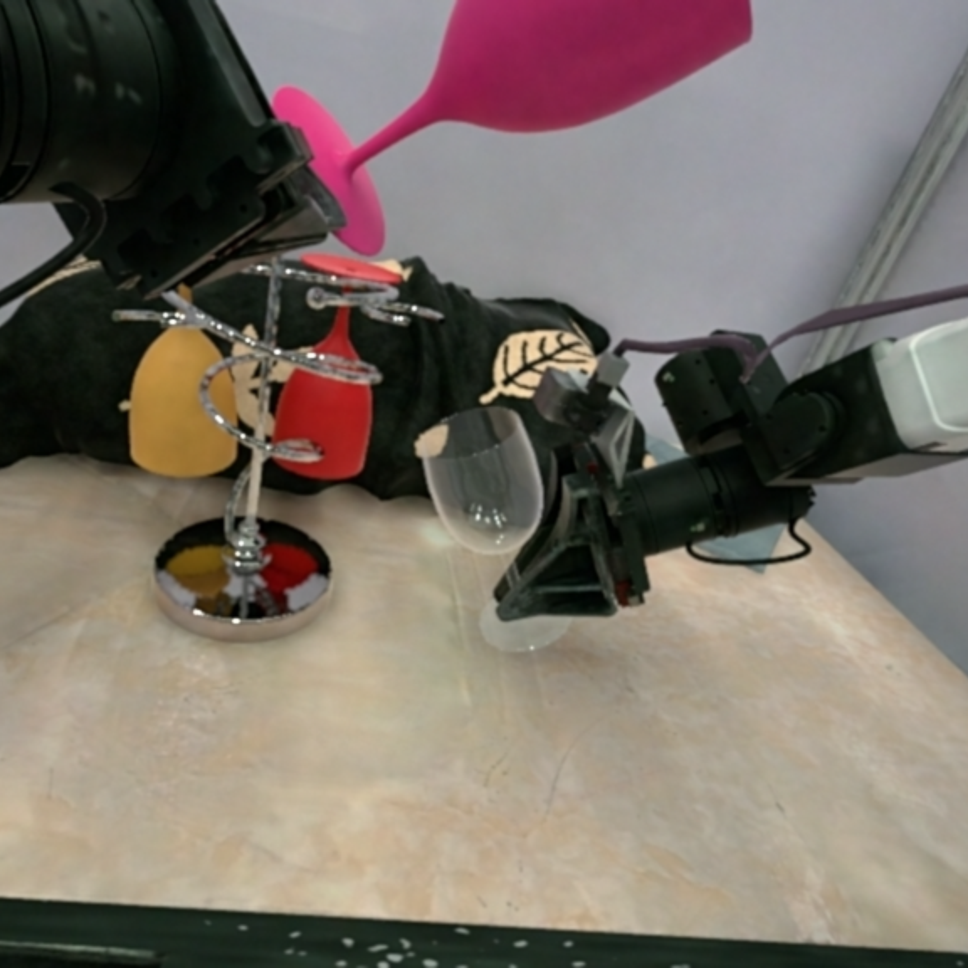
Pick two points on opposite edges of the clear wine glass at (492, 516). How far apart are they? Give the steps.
Real size: about 12.6 cm
Edges: (466, 412), (509, 584)
Size in the image = sqrt((509 - 466)^2 + (584 - 412)^2) = 177 px
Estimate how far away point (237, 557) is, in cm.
51.7
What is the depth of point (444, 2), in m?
0.729
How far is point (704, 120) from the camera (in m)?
0.794
